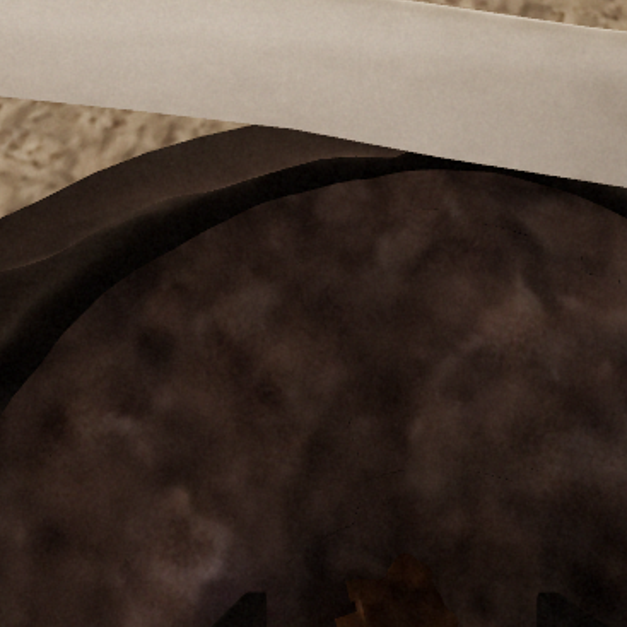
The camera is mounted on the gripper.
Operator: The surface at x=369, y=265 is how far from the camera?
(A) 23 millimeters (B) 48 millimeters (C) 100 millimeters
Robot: C
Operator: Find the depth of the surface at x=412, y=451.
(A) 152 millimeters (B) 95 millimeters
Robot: B
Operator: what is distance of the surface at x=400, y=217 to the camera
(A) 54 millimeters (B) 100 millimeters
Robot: B
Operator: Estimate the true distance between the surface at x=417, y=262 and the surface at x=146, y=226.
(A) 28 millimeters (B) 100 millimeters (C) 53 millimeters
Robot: C
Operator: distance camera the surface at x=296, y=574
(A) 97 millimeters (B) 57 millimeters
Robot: A
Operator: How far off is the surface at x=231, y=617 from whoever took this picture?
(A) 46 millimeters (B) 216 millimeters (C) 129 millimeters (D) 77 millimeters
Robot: D
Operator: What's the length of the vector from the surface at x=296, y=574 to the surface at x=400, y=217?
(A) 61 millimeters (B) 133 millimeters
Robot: A
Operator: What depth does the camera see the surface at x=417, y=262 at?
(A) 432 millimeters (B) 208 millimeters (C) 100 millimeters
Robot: C
